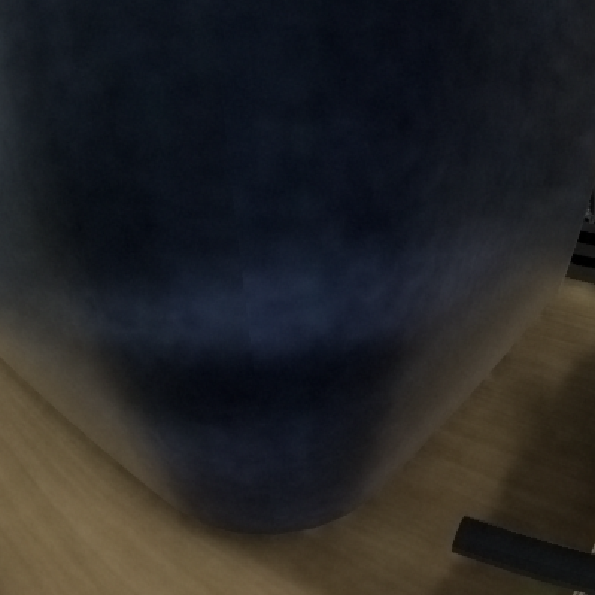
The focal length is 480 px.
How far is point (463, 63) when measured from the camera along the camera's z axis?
74 mm

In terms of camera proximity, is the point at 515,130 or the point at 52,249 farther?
the point at 515,130

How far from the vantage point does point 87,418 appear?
14.8 cm

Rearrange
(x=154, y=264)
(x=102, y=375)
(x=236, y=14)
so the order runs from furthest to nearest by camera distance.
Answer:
(x=102, y=375) → (x=154, y=264) → (x=236, y=14)

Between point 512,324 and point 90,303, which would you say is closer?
point 90,303

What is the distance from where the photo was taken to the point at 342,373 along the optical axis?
0.09 m

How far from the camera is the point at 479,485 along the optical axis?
0.15 meters

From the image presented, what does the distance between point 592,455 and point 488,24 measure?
0.16 meters

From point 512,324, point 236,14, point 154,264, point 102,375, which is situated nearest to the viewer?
point 236,14

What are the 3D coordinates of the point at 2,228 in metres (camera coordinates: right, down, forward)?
(-0.074, -0.020, 0.106)

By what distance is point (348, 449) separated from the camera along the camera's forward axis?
4.23 inches

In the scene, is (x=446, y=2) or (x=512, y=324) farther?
(x=512, y=324)

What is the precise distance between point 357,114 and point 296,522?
0.331 feet

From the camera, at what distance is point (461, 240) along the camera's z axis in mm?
104

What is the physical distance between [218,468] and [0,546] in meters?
0.10

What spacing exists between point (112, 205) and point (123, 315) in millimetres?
23

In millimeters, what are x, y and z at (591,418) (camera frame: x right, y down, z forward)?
(130, 48, 180)

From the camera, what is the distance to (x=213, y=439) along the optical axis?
98 mm

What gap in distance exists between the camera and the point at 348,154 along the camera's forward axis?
69mm

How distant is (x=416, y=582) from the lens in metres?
0.11

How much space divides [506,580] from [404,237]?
3.97 inches

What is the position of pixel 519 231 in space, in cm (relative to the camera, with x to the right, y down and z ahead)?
(7.2, -2.3, 14.5)

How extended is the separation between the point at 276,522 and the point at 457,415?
0.10m
